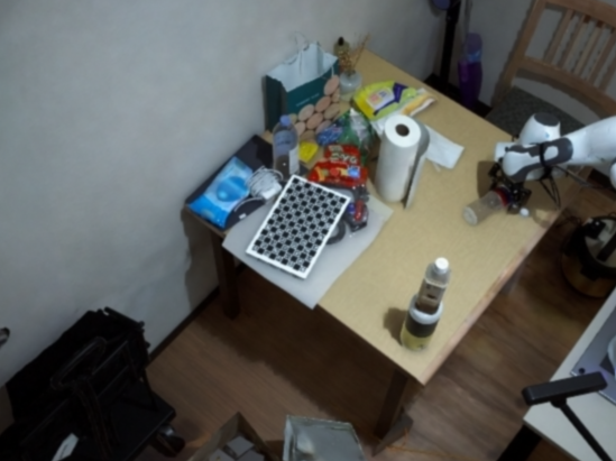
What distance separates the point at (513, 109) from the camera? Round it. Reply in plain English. Relative to the camera, the point at (513, 109) sits at a depth of 2.9 meters.
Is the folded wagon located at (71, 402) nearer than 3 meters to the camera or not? Yes
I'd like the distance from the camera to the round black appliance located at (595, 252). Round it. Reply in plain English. From the lens, the round black appliance located at (595, 252) is about 2.9 meters away.
